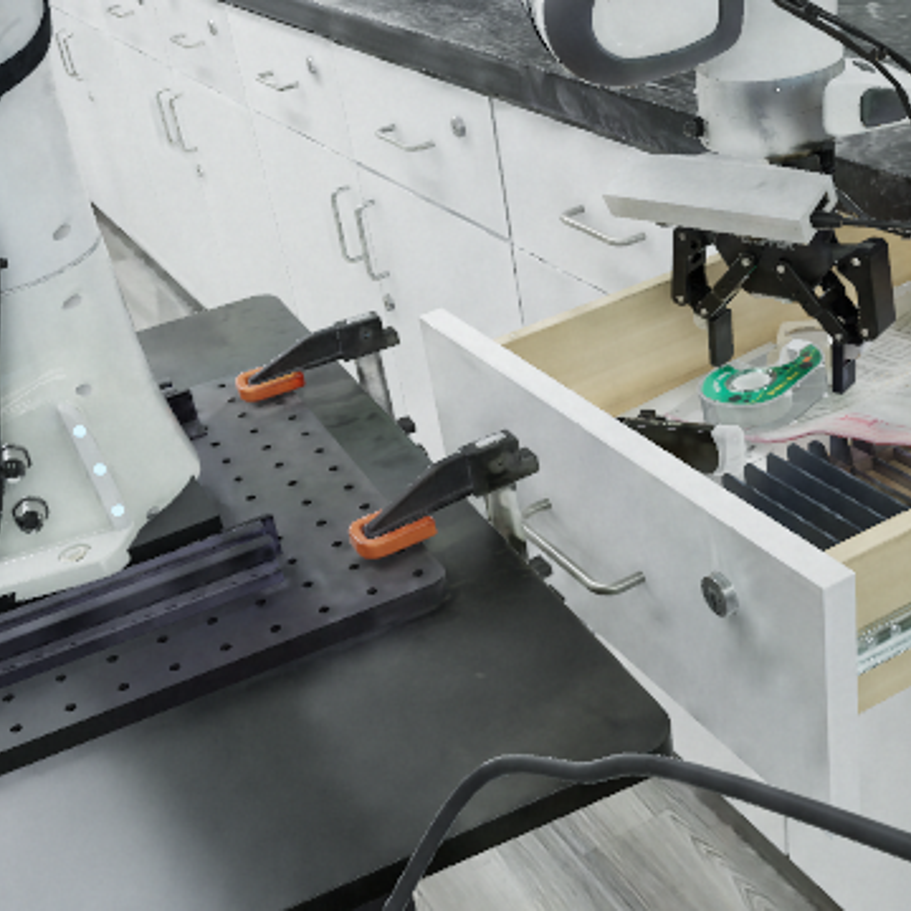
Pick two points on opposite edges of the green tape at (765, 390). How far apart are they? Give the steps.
Real size ≈ 8.6 cm
Edges: (703, 412), (824, 371)
Size in the image = √((824 - 703)² + (412 - 371)²) = 128 px
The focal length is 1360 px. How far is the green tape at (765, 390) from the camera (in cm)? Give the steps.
Distance = focal length × real size / size in the image = 1360 × 8.6 / 128 = 91.4 cm
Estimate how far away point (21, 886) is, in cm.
55.8
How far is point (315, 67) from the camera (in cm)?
176.5
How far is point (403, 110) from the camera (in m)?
1.56
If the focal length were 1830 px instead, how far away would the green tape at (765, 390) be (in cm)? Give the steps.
Distance = focal length × real size / size in the image = 1830 × 8.6 / 128 = 123.0 cm
